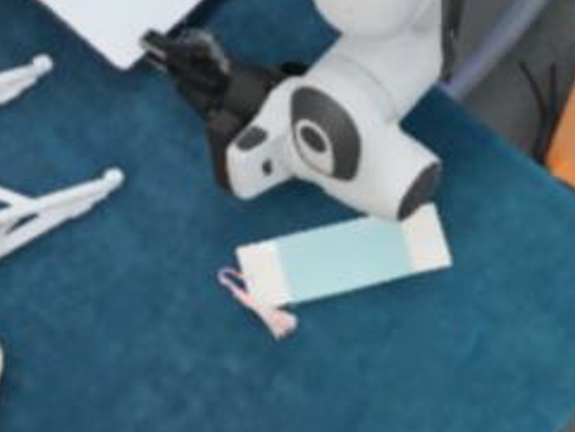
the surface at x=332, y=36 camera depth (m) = 4.59
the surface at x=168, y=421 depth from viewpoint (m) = 4.48
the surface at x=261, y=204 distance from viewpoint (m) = 4.54
